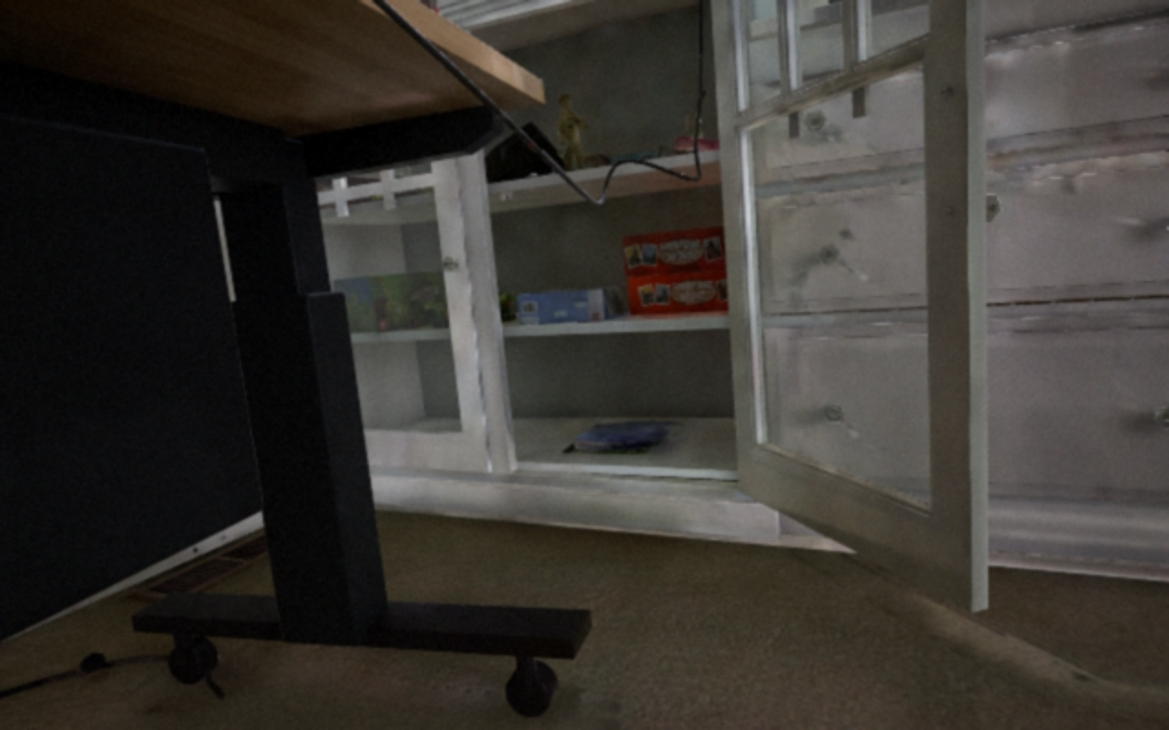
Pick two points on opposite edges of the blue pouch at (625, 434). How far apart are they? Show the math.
True size ≈ 24.2 cm
Edges: (575, 438), (686, 431)
Size in pixels = √((686 - 575)² + (438 - 431)²) = 111 px
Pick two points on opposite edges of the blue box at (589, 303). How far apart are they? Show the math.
True size ≈ 22.7 cm
Edges: (518, 309), (630, 301)
Size in pixels = √((630 - 518)² + (309 - 301)²) = 112 px
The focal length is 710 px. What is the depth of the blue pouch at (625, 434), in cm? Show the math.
Depth = focal length · true size / size in pixels = 710 · 24.2 / 111 = 154.8 cm
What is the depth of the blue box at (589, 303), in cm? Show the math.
Depth = focal length · true size / size in pixels = 710 · 22.7 / 112 = 143.9 cm
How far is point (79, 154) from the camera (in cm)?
45.0
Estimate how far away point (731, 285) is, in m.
1.173
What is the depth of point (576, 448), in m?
1.521
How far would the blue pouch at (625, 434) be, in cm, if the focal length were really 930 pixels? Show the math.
Depth = focal length · true size / size in pixels = 930 · 24.2 / 111 = 202.8 cm
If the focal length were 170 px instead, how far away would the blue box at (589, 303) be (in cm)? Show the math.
Depth = focal length · true size / size in pixels = 170 · 22.7 / 112 = 34.5 cm
